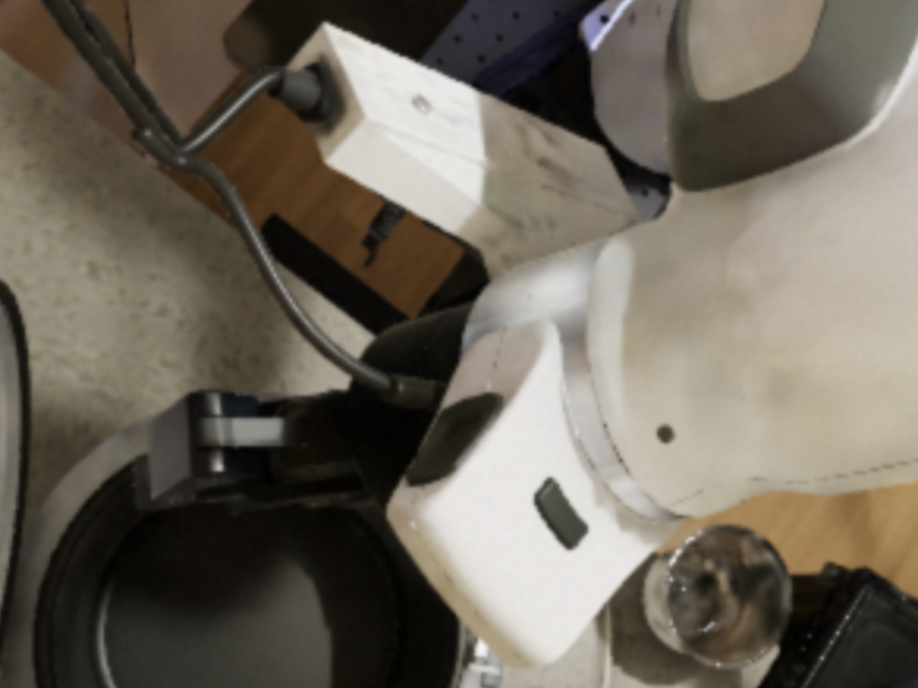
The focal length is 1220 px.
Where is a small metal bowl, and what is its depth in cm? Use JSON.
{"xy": [730, 607], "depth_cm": 99.5}
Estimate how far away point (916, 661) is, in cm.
101.0
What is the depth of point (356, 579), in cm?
83.1
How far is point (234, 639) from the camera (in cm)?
80.2
